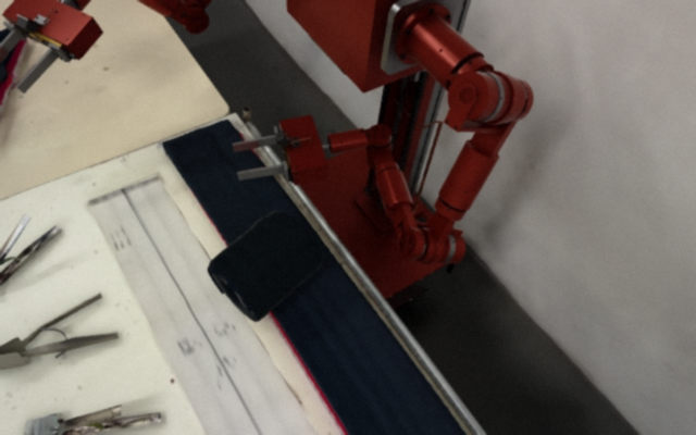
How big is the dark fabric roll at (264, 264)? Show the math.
Real size ≈ 18.5 cm
Opposite edges: (228, 296), (305, 228)
Size in the image = √((305 - 228)² + (296 - 228)²) = 103 px
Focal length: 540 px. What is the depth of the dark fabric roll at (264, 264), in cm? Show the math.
Distance from the camera = focal length × real size / size in the image = 540 × 18.5 / 103 = 97.0 cm
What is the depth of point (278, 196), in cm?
116.0
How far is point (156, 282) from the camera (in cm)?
104.5
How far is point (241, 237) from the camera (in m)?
0.96
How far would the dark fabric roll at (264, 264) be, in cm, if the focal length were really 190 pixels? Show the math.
Distance from the camera = focal length × real size / size in the image = 190 × 18.5 / 103 = 34.1 cm
